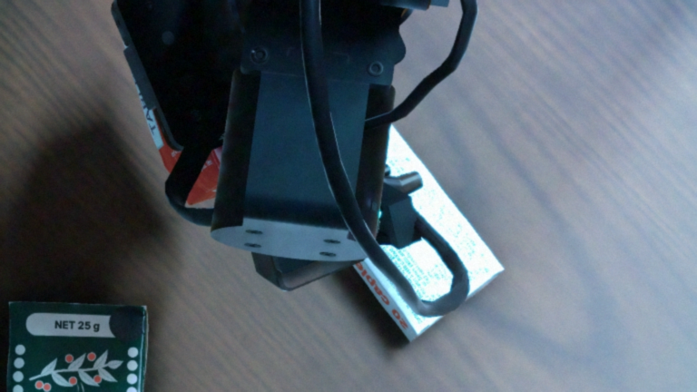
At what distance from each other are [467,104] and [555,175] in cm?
5.3

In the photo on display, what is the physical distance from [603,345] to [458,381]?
70 mm

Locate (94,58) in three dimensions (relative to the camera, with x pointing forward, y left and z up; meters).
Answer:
(1.119, 0.120, 0.065)

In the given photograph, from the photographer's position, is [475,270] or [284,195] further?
[475,270]

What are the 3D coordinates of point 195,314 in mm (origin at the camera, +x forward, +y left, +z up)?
(1098, 71, -55)

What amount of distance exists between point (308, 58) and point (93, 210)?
0.461m

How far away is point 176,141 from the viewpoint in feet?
2.948

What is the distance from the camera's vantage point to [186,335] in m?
1.096

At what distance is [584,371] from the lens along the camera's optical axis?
110.3 cm

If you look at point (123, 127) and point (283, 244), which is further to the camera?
point (123, 127)

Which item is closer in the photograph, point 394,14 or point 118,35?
point 394,14

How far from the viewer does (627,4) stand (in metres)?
1.139

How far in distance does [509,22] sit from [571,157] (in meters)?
0.072

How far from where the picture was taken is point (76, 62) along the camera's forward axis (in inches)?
44.02

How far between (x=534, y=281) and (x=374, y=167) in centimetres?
31.3

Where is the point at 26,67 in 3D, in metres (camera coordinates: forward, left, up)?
(1.116, 0.151, 0.060)

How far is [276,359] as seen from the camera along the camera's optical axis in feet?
3.595

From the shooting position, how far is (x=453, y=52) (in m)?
0.776

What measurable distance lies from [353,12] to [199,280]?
1.088ft

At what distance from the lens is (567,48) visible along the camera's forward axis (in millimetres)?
1133

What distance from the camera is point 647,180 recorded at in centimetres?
112.2
